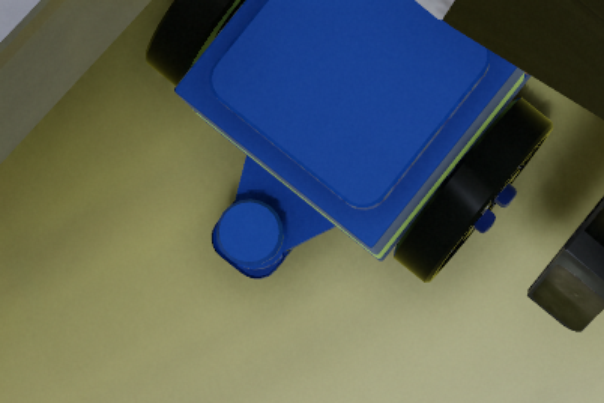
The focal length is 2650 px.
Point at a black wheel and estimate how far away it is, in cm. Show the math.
Position in the image: (502, 143)
Edge pixels: (408, 269), (536, 109)
Apparent span = √((536 − 408)² + (269 − 109)²) = 205 px
Real span ≈ 2.6 cm
Depth = focal length × real span / apparent span = 2650 × 2.6 / 205 = 33.6 cm
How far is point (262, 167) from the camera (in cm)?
35.0
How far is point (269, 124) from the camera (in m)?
0.31
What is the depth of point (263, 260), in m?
0.34
